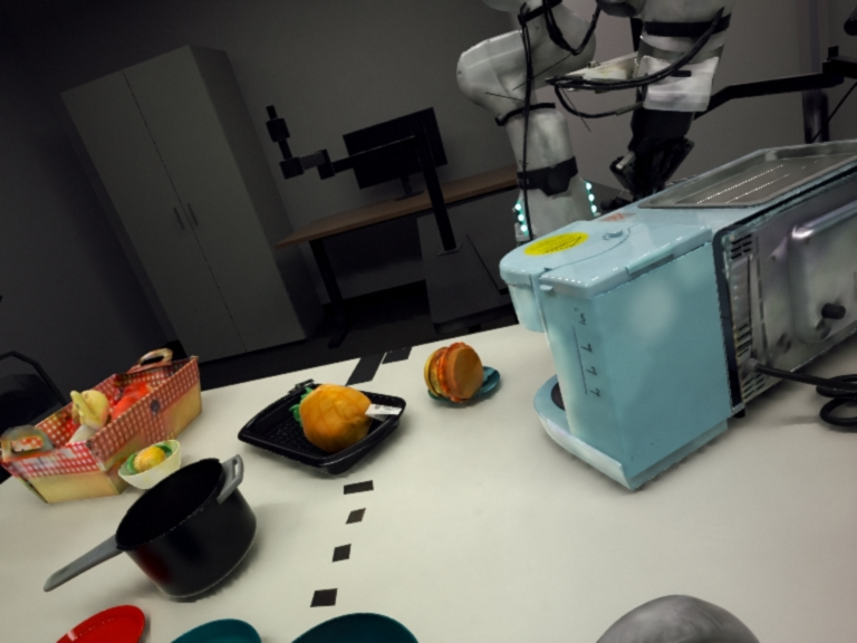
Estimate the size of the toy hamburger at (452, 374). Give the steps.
Real span ≈ 8.0 cm
Edge pixels: (427, 387), (480, 360)
Apparent span = √((480 - 427)² + (387 - 360)²) = 59 px
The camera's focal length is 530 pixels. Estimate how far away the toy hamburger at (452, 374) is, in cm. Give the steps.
Depth = focal length × real span / apparent span = 530 × 8.0 / 59 = 71.9 cm
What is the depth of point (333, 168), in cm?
117.7
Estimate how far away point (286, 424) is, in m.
0.803
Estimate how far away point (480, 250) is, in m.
1.306
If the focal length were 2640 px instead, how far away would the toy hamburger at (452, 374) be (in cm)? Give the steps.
Depth = focal length × real span / apparent span = 2640 × 8.0 / 59 = 358.0 cm
